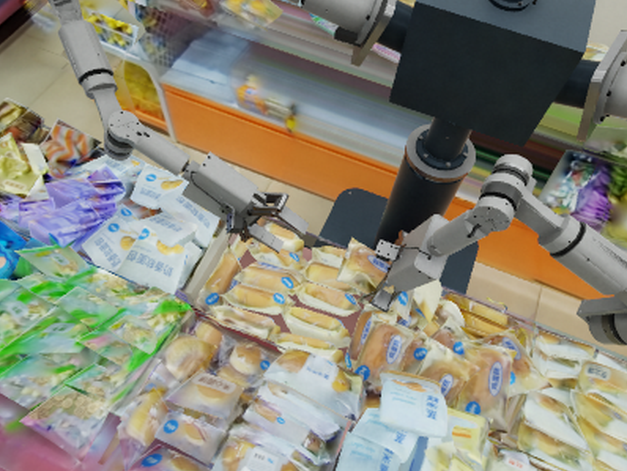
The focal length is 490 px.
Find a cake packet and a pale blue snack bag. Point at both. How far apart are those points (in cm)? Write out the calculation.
Cake packet: at (544, 408), depth ≈ 85.1 cm
Pale blue snack bag: at (363, 457), depth ≈ 62.3 cm
Difference across the image ≈ 34.3 cm
Depth difference = 85.1 - 62.3 = 22.8 cm
Total distance = √(difference across the image² + depth difference²) = √(34.3² + 22.8²) = 41.2 cm
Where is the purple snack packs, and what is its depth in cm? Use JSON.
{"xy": [55, 238], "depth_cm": 90.0}
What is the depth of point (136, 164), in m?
1.093
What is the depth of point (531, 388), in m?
0.873
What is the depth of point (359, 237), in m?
1.690
